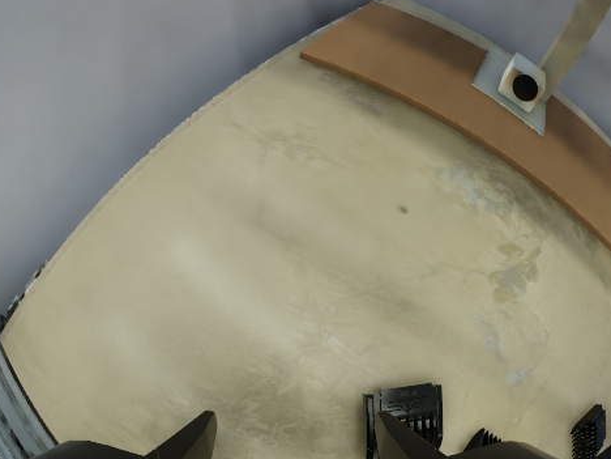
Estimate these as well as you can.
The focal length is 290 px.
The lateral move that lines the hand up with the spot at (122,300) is 0.12 m to the left.
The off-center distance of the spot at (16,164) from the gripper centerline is 0.21 m to the left.
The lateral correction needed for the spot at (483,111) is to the right.
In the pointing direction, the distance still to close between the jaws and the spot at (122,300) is 0.07 m.
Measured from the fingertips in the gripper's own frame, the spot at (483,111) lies 0.19 m to the right, 0.18 m up and 0.15 m forward.
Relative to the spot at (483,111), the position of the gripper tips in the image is lower.
